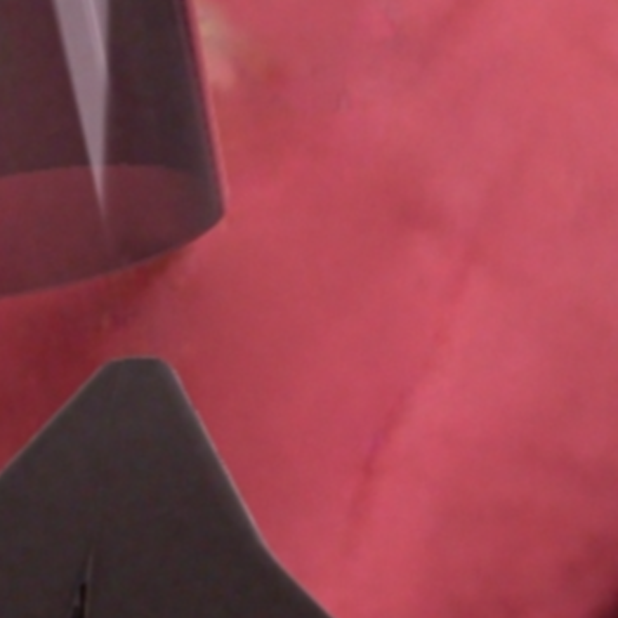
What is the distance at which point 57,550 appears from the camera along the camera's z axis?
53 millimetres

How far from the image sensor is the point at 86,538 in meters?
0.055

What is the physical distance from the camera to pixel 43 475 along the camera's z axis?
62 millimetres

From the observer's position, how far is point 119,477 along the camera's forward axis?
2.43 inches

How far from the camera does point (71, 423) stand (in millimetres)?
70

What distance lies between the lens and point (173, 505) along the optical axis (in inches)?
2.30

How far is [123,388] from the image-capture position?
0.077 metres

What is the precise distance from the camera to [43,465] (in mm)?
63

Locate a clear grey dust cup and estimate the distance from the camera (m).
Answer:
(36,74), 0.132 m
